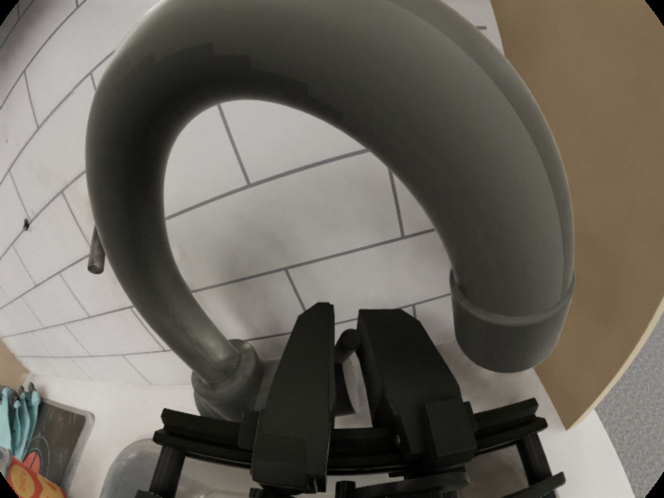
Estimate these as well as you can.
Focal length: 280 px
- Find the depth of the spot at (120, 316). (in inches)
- The camera is 5.1 in from the spot at (120, 316).
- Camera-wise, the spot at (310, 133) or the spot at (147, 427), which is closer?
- The spot at (310, 133) is closest.
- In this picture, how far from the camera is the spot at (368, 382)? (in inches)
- It's about 2.9 in away.
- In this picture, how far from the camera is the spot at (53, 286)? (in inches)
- Maybe 4.7 in.
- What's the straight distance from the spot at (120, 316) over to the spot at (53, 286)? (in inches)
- Just about 2.6 in.
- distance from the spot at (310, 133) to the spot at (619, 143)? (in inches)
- roughly 3.7 in
